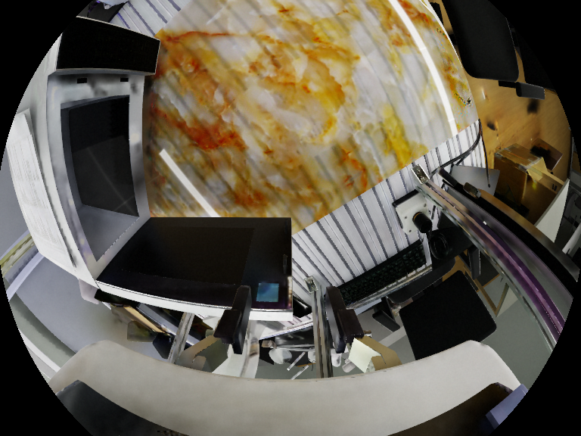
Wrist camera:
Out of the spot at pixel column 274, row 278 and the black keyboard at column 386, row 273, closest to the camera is the spot at pixel column 274, row 278.
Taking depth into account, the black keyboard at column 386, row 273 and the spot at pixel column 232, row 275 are 19.0 inches apart.
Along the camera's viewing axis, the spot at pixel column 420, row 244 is 20.3 inches out.
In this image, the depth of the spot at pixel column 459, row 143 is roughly 14.7 inches.
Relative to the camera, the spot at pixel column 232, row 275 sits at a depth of 11.4 inches.
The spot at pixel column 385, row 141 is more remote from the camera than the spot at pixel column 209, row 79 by 2.7 inches.
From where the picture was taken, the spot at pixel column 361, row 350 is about 3.4 inches away.
